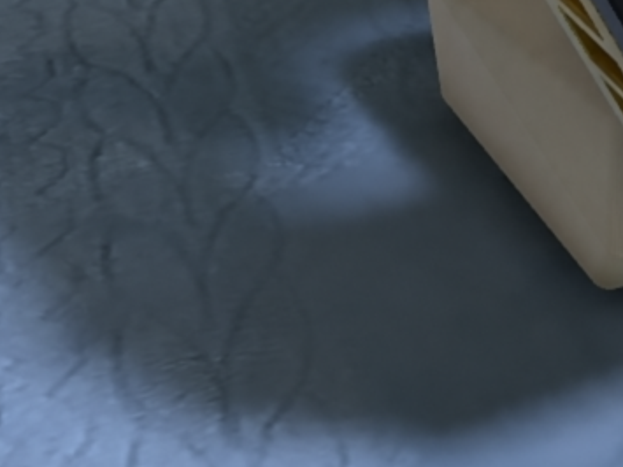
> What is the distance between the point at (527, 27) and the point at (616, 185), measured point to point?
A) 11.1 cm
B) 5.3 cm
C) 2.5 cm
C) 2.5 cm
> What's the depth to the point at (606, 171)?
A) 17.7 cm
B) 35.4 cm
A) 17.7 cm
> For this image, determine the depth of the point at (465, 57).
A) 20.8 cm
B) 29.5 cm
A) 20.8 cm
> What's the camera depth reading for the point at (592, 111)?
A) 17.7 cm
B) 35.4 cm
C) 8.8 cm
A) 17.7 cm
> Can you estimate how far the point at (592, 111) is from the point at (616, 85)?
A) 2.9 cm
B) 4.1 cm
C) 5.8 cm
B) 4.1 cm
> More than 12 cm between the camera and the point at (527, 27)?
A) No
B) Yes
B) Yes
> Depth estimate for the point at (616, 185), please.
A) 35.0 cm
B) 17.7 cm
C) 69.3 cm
B) 17.7 cm
